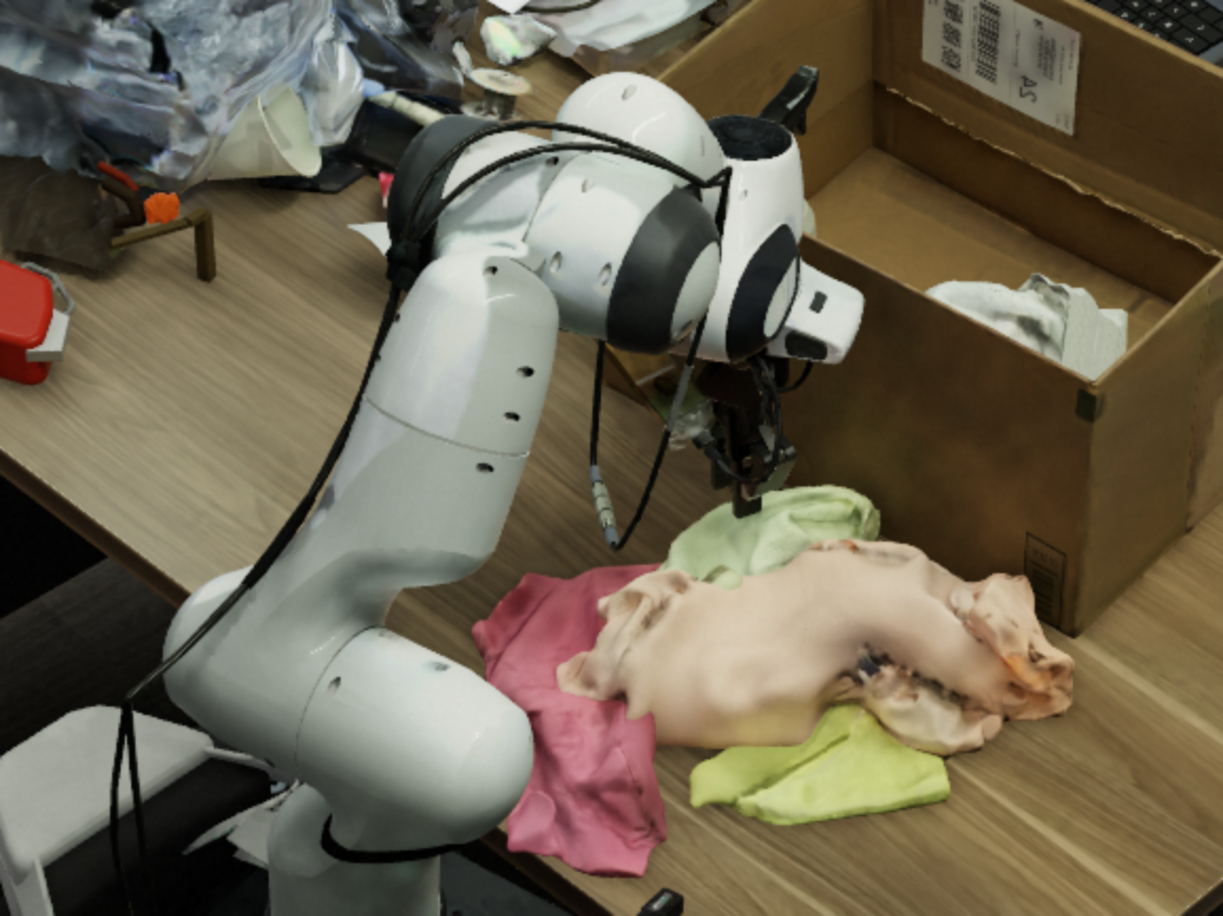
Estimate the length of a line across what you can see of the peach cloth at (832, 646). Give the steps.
True size ≈ 34.9 cm
Endpoints: (599, 634), (1072, 659)
Apparent size = √((1072 - 599)² + (659 - 634)²) = 474 px
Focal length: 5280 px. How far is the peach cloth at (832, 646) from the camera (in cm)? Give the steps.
Depth = focal length · true size / apparent size = 5280 · 34.9 / 474 = 388.8 cm
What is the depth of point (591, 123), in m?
3.393
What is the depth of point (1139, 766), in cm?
387.6
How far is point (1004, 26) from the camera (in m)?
4.178
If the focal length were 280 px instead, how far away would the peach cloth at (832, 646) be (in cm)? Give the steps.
Depth = focal length · true size / apparent size = 280 · 34.9 / 474 = 20.6 cm
